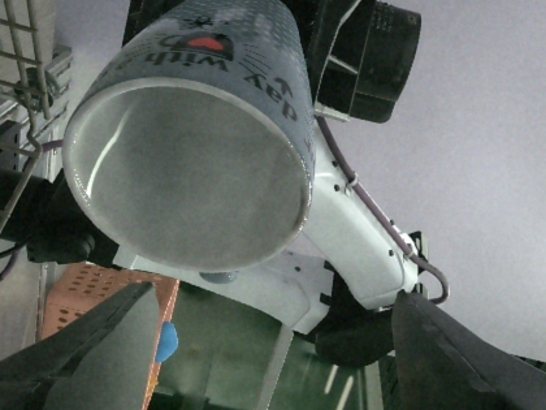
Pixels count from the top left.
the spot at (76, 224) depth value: 50.8 cm
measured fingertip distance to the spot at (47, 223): 42.1 cm
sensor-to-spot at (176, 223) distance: 20.4 cm
